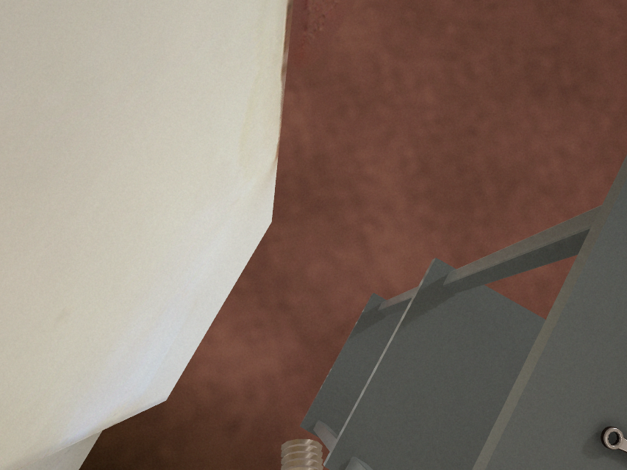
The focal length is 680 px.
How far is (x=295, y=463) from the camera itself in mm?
91

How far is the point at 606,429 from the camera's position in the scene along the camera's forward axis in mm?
425

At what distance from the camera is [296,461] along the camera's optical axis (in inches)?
3.59

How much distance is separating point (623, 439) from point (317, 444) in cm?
39.5

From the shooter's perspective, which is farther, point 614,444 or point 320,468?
point 614,444

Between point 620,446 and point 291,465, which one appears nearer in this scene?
point 291,465

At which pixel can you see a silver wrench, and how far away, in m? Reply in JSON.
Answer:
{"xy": [624, 443], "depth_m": 0.425}

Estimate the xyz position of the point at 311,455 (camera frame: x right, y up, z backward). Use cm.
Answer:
(0.0, -3.0, -9.2)

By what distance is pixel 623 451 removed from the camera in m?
0.42

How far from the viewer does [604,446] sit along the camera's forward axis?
425mm

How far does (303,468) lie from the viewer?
0.297 ft

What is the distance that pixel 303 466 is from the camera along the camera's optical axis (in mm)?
91

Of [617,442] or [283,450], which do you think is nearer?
[283,450]

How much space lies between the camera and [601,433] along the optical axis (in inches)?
16.77

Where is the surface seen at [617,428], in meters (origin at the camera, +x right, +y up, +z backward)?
(0.189, -0.119, -0.427)
